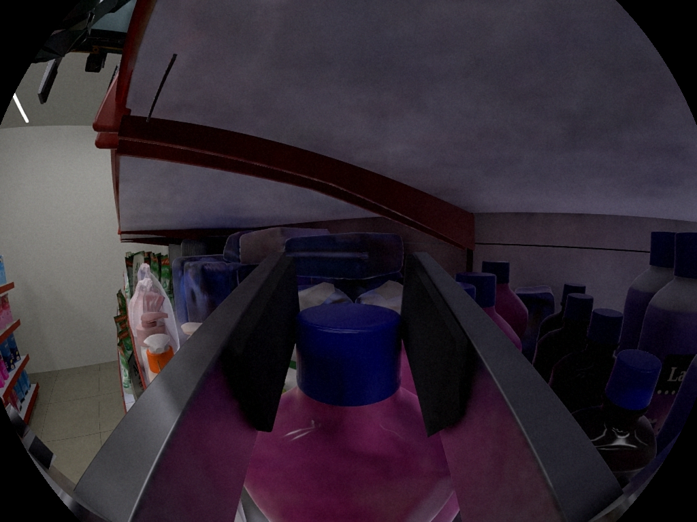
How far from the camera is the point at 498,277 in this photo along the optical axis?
21.7 centimetres

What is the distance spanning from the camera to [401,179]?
21.2 centimetres

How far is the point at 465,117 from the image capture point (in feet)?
0.295

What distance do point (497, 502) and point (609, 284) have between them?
0.500 m

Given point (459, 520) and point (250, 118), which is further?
point (459, 520)

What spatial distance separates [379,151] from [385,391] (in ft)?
0.426

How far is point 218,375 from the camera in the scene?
30mm

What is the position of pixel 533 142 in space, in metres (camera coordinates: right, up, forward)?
(0.097, 0.062, 0.100)

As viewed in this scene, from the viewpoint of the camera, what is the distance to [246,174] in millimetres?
125

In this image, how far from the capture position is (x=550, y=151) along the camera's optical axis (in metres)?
0.106

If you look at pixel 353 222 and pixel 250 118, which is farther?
pixel 353 222

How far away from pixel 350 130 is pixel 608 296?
491 mm

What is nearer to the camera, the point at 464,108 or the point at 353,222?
the point at 464,108

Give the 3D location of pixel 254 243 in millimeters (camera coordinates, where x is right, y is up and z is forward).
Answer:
(-191, 35, 498)

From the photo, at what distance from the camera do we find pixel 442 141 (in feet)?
0.392

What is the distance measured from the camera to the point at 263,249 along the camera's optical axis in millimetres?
488

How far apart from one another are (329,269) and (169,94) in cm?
37.8

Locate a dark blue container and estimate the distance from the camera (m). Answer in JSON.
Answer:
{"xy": [367, 249], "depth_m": 0.414}
